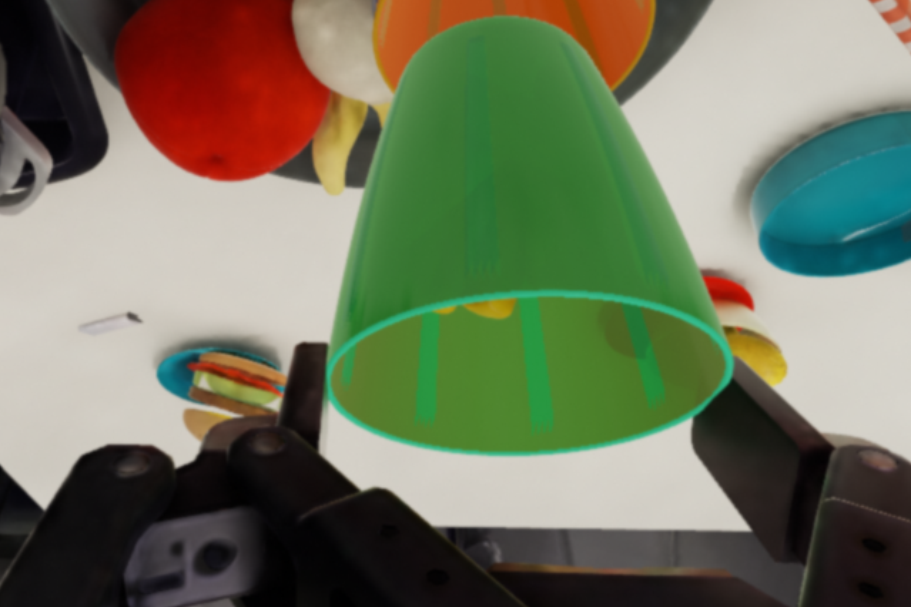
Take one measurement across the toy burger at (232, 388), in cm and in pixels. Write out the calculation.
Actual span ≈ 3.7 cm
Edge pixels: (226, 410), (241, 357)
Span in pixels = √((241 - 226)² + (410 - 357)²) = 55 px
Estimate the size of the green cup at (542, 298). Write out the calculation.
Actual span ≈ 9.3 cm
Edge pixels: (511, 455), (590, 58)
Span in pixels = √((590 - 511)² + (455 - 58)²) = 405 px
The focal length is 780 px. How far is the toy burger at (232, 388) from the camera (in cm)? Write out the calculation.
Distance = focal length × actual span / span in pixels = 780 × 3.7 / 55 = 52.5 cm
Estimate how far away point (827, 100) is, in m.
0.379
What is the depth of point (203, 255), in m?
0.487
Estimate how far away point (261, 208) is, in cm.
45.0
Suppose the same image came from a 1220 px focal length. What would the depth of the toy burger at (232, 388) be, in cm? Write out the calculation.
Distance = focal length × actual span / span in pixels = 1220 × 3.7 / 55 = 82.1 cm
